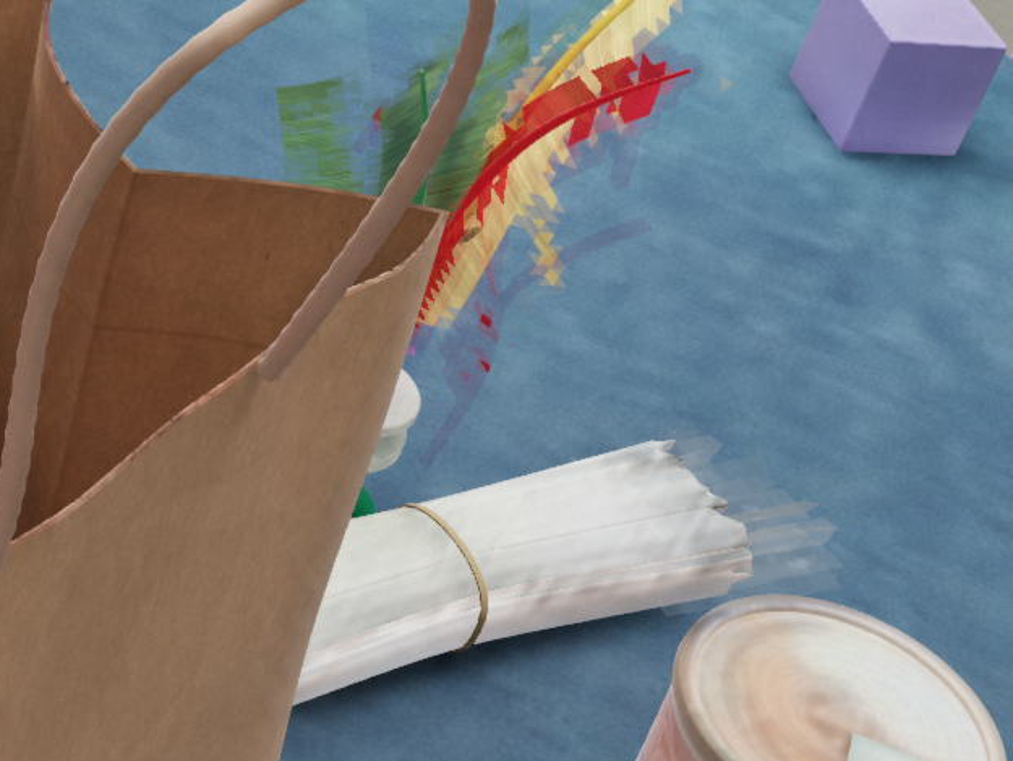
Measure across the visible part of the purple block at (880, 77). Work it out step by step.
Real span ≈ 7.7 cm
Edges: (789, 77), (991, 77)
Span in the image = 991 - 789 = 202 px
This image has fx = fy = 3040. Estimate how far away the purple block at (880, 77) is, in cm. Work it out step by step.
Depth = focal length · real span / span in the image = 3040 · 7.7 / 202 = 115.9 cm
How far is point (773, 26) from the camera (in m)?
1.20
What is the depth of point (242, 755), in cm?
56.4
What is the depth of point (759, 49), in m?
1.18
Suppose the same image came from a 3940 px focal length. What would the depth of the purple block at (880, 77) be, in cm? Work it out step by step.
Depth = focal length · real span / span in the image = 3940 · 7.7 / 202 = 150.2 cm
